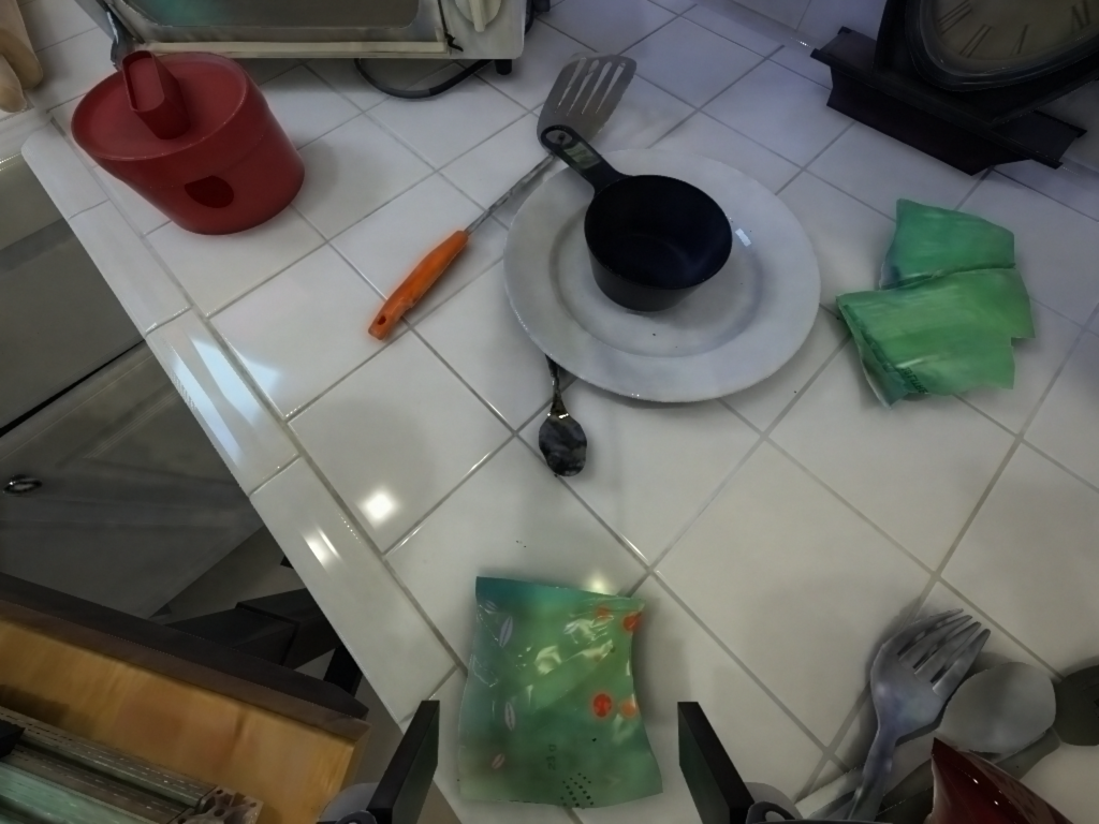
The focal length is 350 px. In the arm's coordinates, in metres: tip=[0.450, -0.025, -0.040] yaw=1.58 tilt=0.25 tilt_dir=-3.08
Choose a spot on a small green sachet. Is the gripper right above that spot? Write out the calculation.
Small green sachet: at (572, 734)
Spot straight below the gripper: (557, 684)
Gap right in the image ≈ 0.007 m
Gap up in the image ≈ -0.020 m
Image right, in the arm's axes = (cos(yaw), sin(yaw)) = (cos(1.58), sin(1.58)) = (-0.009, 1.000)
Image up, in the arm's axes = (-sin(yaw), cos(yaw)) = (-1.000, -0.009)
Move = gap right × image right + gap up × image up = 0.007 × (-0.009, 1.000) + (-0.020) × (-1.000, -0.009) = (0.020, 0.007) m
Target = tip + move = (0.450, -0.025) + (0.020, 0.007) = (0.470, -0.018) m
Length of the move = √(0.020² + 0.007²) = 0.021 m
Lined up (within 0.02 m)? 0.021 ≥ 0.02, so no
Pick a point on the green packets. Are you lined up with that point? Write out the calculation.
Green packets: at (967, 318)
Spot straight below the gripper: (557, 684)
Gap right in the image ≈ 0.267 m
Gap up in the image ≈ 0.195 m
Image right, in the arm's axes = (cos(yaw), sin(yaw)) = (cos(1.58), sin(1.58)) = (-0.009, 1.000)
Image up, in the arm's axes = (-sin(yaw), cos(yaw)) = (-1.000, -0.009)
Move = gap right × image right + gap up × image up = 0.267 × (-0.009, 1.000) + 0.195 × (-1.000, -0.009) = (-0.197, 0.265) m
Target = tip + move = (0.450, -0.025) + (-0.197, 0.265) = (0.253, 0.240) m
Length of the move = √((-0.197)² + 0.265²) = 0.330 m
Lined up (within 0.02 m)? 0.330 ≥ 0.02, so no
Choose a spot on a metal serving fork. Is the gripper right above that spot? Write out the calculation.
Metal serving fork: at (902, 699)
Spot straight below the gripper: (557, 684)
Gap right in the image ≈ 0.170 m
Gap up in the image ≈ -0.014 m
Image right, in the arm's axes = (cos(yaw), sin(yaw)) = (cos(1.58), sin(1.58)) = (-0.009, 1.000)
Image up, in the arm's axes = (-sin(yaw), cos(yaw)) = (-1.000, -0.009)
Move = gap right × image right + gap up × image up = 0.170 × (-0.009, 1.000) + (-0.014) × (-1.000, -0.009) = (0.012, 0.170) m
Target = tip + move = (0.450, -0.025) + (0.012, 0.170) = (0.462, 0.145) m
Length of the move = √(0.012² + 0.170²) = 0.170 m
Lined up (within 0.02 m)? 0.170 ≥ 0.02, so no
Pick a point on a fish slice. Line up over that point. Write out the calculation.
Fish slice: at (421, 274)
Spot straight below the gripper: (557, 684)
Gap right in the image ≈ -0.095 m
Gap up in the image ≈ 0.236 m
Image right, in the arm's axes = (cos(yaw), sin(yaw)) = (cos(1.58), sin(1.58)) = (-0.009, 1.000)
Image up, in the arm's axes = (-sin(yaw), cos(yaw)) = (-1.000, -0.009)
Move = gap right × image right + gap up × image up = -0.095 × (-0.009, 1.000) + 0.236 × (-1.000, -0.009) = (-0.235, -0.097) m
Target = tip + move = (0.450, -0.025) + (-0.235, -0.097) = (0.215, -0.122) m
Length of the move = √((-0.235)² + (-0.097)²) = 0.254 m
Lined up to begin with (within 0.02 m)? 0.254 ≥ 0.02, so no
